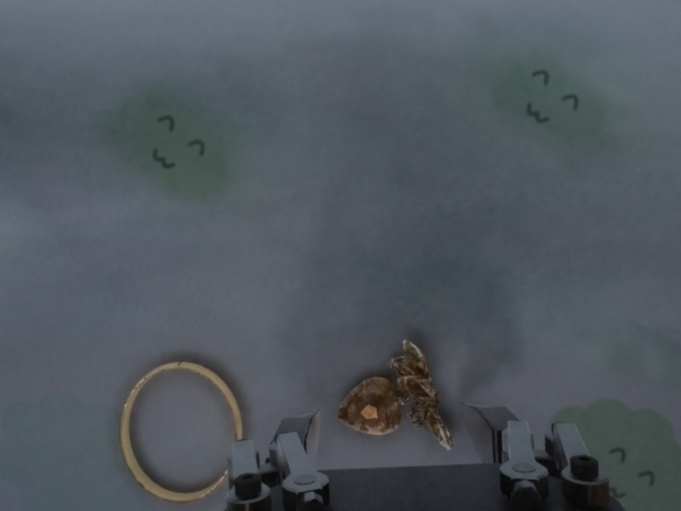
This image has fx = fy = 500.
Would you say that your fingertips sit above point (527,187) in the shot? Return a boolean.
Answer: false
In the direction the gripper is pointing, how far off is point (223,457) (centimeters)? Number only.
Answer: 0.9
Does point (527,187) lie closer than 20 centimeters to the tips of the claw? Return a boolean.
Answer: true
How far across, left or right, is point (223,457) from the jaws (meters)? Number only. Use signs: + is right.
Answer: -0.079
